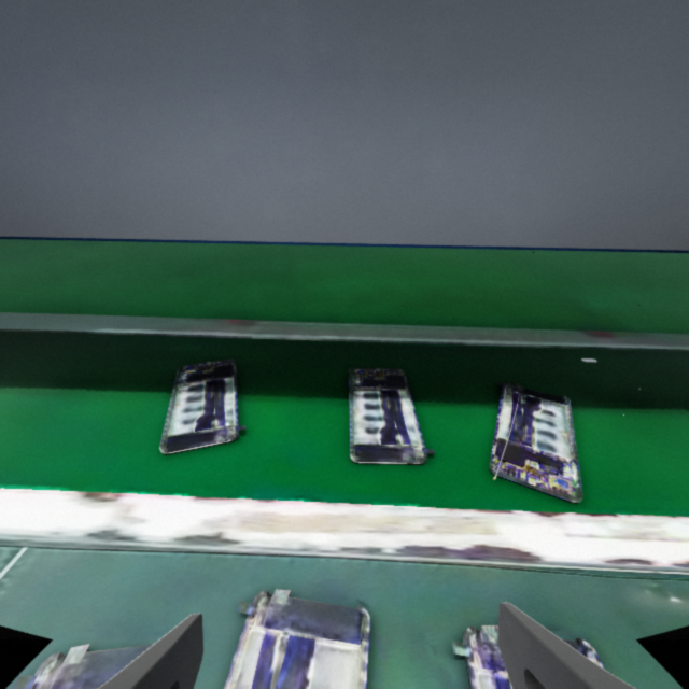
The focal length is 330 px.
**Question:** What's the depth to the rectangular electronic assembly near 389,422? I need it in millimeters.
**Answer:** Its depth is about 371 mm.

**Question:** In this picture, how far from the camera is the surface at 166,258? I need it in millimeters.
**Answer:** Estimated at 995 mm.

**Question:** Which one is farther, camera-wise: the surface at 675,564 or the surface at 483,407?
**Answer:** The surface at 483,407 is further.

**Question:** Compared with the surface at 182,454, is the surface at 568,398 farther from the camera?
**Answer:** yes

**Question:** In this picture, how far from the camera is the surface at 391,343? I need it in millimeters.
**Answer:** I'd estimate 544 mm.

